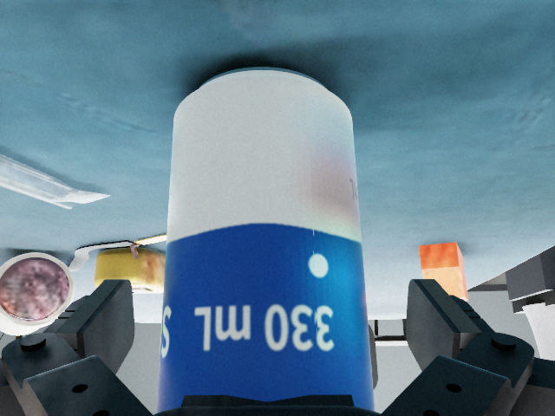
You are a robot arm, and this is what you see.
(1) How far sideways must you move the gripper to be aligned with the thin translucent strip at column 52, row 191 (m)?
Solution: Left 0.108 m
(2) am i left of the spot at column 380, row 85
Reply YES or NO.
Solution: YES
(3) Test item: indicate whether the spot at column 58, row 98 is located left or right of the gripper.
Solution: Left
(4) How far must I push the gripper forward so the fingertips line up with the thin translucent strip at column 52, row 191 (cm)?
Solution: 8.6 cm
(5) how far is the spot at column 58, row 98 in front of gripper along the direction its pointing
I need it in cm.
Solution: 3.0 cm
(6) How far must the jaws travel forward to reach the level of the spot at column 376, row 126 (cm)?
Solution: 4.9 cm
